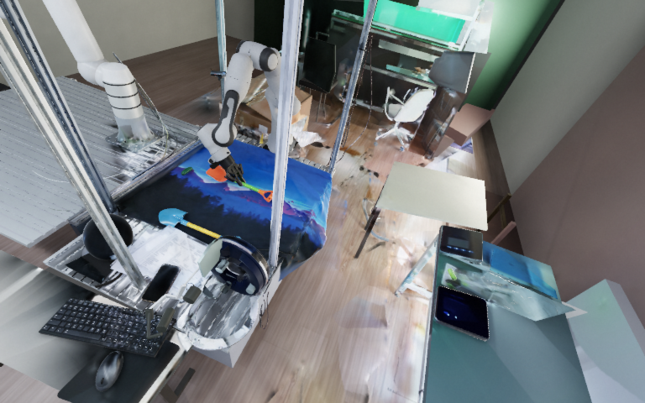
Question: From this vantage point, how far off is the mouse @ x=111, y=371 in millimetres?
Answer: 823

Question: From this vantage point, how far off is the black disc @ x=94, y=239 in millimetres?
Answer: 1058

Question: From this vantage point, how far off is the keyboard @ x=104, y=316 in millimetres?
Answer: 937

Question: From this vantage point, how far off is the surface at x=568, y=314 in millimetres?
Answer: 1311

